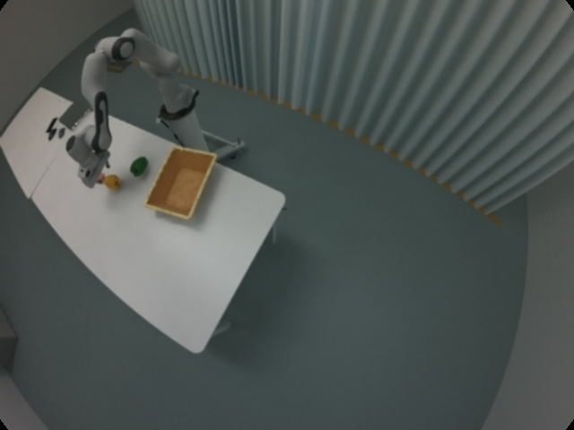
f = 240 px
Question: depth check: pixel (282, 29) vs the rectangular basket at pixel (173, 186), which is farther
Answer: pixel (282, 29)

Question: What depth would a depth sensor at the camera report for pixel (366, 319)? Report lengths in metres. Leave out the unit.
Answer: 1.61

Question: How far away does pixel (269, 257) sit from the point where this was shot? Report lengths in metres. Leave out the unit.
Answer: 1.74

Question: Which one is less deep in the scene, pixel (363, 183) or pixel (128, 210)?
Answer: pixel (128, 210)

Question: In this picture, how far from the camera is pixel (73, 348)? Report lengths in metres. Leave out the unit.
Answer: 1.31

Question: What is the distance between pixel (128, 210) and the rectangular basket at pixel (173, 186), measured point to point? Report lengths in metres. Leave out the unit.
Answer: 0.27

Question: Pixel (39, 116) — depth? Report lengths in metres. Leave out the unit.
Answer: 1.28

